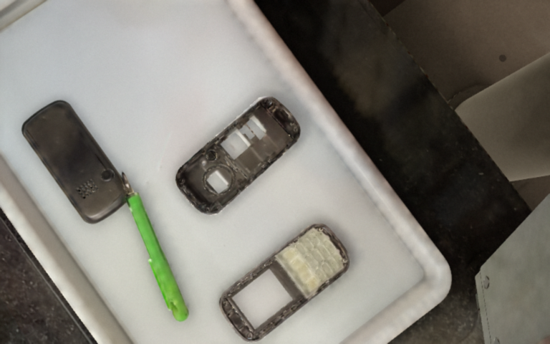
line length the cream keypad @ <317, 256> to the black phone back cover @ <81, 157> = 19.5cm
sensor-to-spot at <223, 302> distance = 41.7cm
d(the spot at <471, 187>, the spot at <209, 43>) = 23.8cm
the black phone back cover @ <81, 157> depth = 41.8cm
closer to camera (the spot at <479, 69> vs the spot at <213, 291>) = the spot at <213, 291>
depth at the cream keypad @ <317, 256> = 42.1cm
